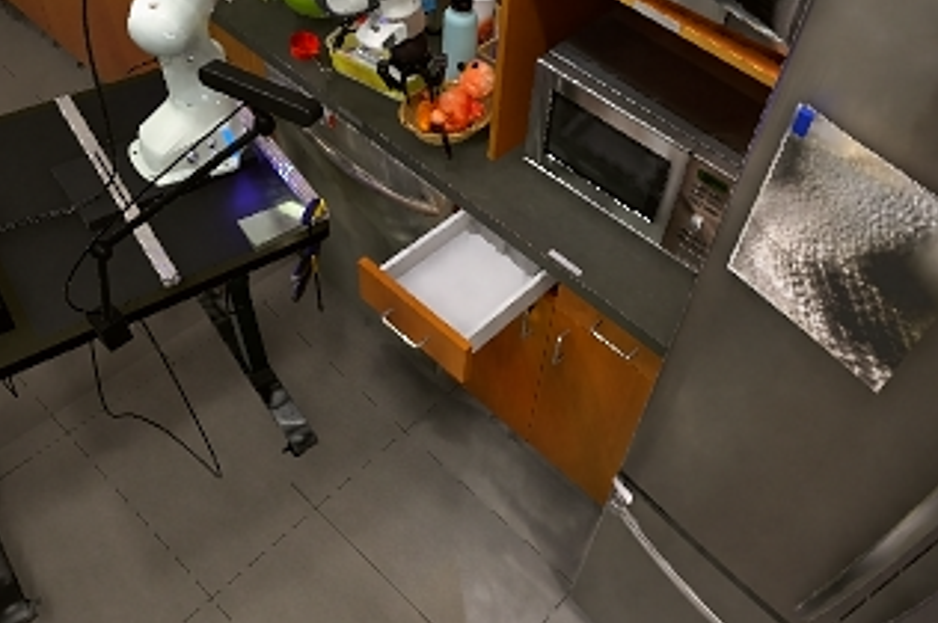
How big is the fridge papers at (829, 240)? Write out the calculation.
True size ≈ 22.0 cm
Endpoints: (760, 192), (937, 315)
Apparent size = √((937 − 760)² + (315 − 192)²) = 216 px
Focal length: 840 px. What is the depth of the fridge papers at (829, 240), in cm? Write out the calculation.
Depth = focal length × true size ÷ apparent size = 840 × 22.0 ÷ 216 = 85.6 cm
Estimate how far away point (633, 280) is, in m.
1.604
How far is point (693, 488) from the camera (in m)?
1.346
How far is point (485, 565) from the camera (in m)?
2.067
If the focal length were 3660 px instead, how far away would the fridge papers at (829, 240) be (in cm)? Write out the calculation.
Depth = focal length × true size ÷ apparent size = 3660 × 22.0 ÷ 216 = 372.8 cm
